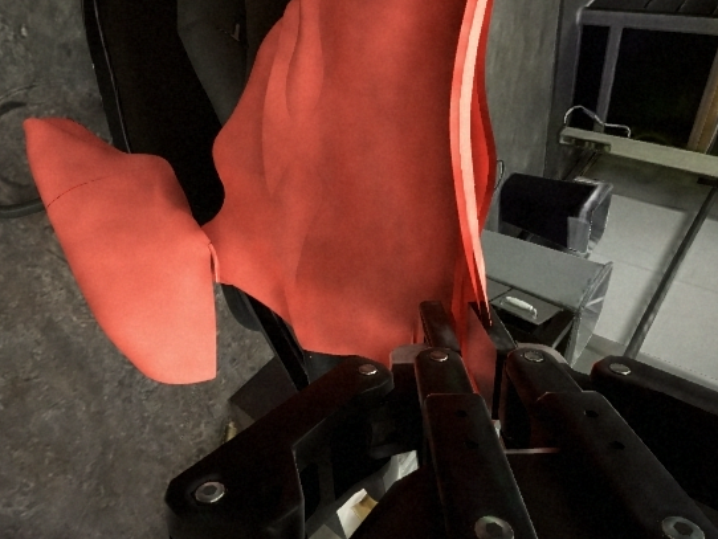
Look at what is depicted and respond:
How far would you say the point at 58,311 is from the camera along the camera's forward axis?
3.645ft

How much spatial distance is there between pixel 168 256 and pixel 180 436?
1.50 m

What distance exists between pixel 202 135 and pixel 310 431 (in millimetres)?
574

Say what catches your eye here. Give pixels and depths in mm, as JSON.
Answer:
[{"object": "black backpack", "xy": [215, 12], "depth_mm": 409}, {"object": "pink cloth", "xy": [392, 224], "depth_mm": 178}]

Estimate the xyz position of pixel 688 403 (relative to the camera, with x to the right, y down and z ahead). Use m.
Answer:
(0.067, 0.027, 0.108)

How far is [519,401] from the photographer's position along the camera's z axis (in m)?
0.13

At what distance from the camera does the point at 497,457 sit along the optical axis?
0.09 meters

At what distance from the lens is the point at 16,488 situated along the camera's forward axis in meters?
1.19

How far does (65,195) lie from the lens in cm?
24.1

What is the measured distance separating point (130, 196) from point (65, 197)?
32 mm

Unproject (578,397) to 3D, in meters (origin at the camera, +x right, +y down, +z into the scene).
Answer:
(0.043, 0.025, 0.103)

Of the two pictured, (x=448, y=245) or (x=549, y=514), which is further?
(x=448, y=245)

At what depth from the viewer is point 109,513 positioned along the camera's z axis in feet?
4.74

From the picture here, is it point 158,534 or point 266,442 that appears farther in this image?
point 158,534

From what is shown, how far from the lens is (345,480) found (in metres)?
0.12

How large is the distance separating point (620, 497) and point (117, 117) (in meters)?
0.75

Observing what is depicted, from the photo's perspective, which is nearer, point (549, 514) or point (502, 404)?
point (549, 514)

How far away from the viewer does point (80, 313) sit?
1.15 m
